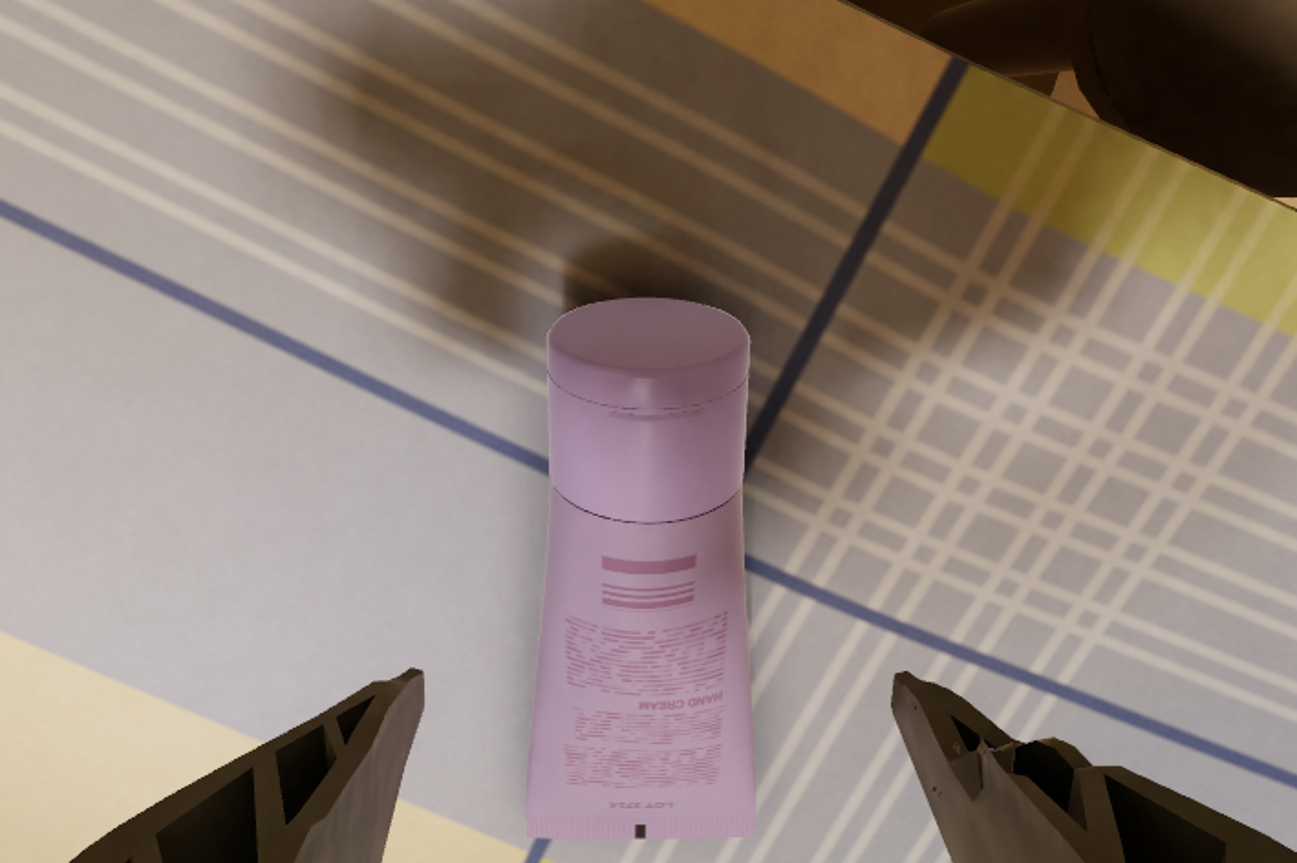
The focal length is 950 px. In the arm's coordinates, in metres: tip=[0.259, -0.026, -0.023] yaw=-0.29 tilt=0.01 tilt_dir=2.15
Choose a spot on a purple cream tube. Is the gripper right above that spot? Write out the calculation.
Purple cream tube: at (683, 681)
Going straight down, the gripper lands at: (645, 562)
Error right in the picture ≈ 0.007 m
Error up in the picture ≈ -0.026 m
Picture right, in the arm's axes = (cos(yaw), sin(yaw)) = (cos(-0.29), sin(-0.29)) = (0.958, -0.286)
Picture up, in the arm's axes = (-sin(yaw), cos(yaw)) = (0.286, 0.958)
Move = error right · picture right + error up · picture up = 0.007 · (0.958, -0.286) + (-0.026) · (0.286, 0.958) = (-0.001, -0.027) m
New position = tip + move = (0.259, -0.026) + (-0.001, -0.027) = (0.258, -0.053) m
Length of the move = √((-0.001)² + (-0.027)²) = 0.027 m
Lined up (within 0.02 m)? 0.027 ≥ 0.02, so no
